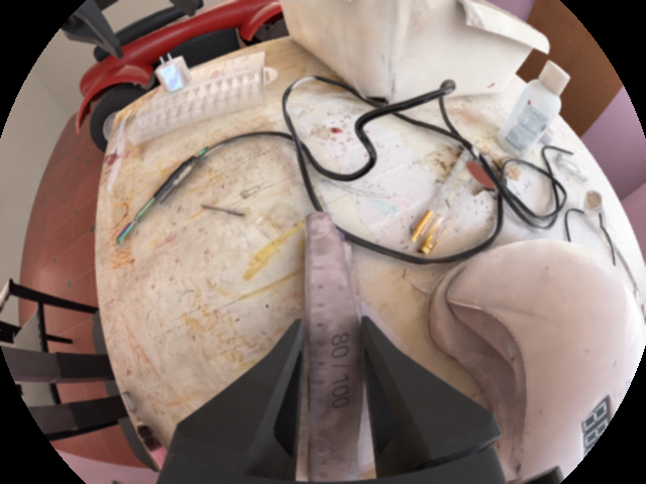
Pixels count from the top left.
Relative to the end effector, the white plug adapter falls on the left.
Centering the claw on the clear nail art brush at (418, 231) means moving it 6 centimeters right and 3 centimeters up.
The range from the camera to the clear nail art brush at (418, 231) is 15 centimeters.
To be level with the clear plastic tray at (133, 137), the gripper must still advance 14 centimeters.
The horizontal and vertical correction to target the white plastic bottle at (522, 130) is 20 centimeters right and 12 centimeters up.
In my own camera frame, to point at the white plug adapter I have to go up.
In the wrist camera view, aligning the jaws with the clear plastic tray at (133, 137) takes a move of 22 centimeters left and 11 centimeters up.
The white plastic bottle at (522, 130) is at a depth of 16 centimeters.
